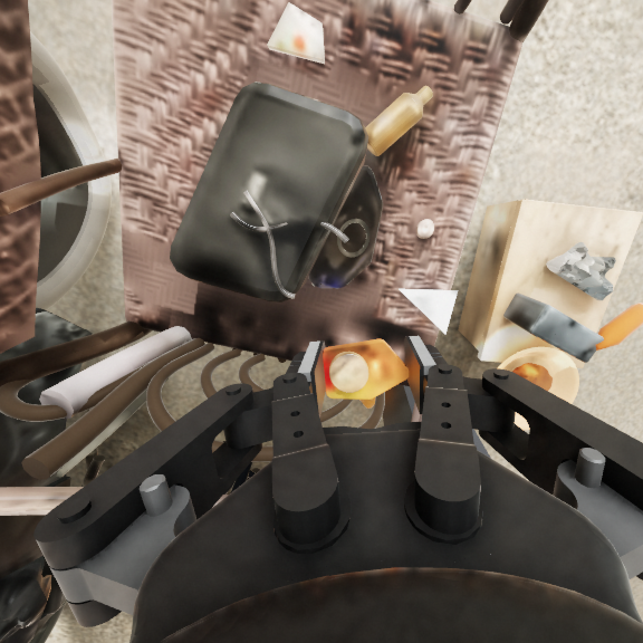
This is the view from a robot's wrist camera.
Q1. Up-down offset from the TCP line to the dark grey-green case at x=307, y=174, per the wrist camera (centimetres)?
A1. 11.7cm up in the tool frame.

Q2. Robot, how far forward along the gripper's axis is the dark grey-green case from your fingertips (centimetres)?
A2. Approx. 22.4cm.

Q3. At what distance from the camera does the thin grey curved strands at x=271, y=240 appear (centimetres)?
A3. Roughly 34.8cm.

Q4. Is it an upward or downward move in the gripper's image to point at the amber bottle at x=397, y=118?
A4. Move up in the image.

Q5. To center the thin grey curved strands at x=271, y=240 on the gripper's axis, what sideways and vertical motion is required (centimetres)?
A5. Correction is 10.1cm left and 4.8cm up.

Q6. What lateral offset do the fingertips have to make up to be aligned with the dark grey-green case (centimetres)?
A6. About 5.7cm left.

